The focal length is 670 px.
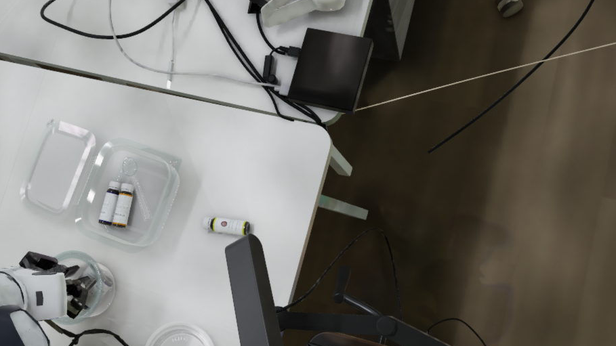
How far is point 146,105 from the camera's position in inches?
47.95

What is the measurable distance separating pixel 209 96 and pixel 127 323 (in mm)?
427

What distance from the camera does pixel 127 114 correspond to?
1.222m

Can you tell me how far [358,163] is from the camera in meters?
1.856

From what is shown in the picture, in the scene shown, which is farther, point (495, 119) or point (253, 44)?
point (495, 119)

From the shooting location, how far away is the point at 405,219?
1.797 meters

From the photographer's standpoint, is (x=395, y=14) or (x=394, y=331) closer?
(x=394, y=331)

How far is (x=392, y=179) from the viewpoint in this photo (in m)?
1.828

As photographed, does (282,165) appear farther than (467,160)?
No

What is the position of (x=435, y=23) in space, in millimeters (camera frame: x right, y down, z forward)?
(357, -420, 1898)

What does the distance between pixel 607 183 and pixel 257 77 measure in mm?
1013

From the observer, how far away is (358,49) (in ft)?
3.699

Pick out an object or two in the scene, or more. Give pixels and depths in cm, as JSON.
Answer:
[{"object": "power brick", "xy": [343, 63], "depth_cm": 112.8}, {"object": "clear plastic spoon", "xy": [126, 166], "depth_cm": 119.2}, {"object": "round lid", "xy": [192, 338], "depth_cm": 110.3}]

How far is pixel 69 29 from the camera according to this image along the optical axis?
1.141 metres

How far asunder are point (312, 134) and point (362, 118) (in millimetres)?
761

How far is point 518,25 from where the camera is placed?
6.067 ft

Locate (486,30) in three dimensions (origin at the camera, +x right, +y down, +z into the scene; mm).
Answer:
(490, -392, 1864)

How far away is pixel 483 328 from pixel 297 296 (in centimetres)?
48.7
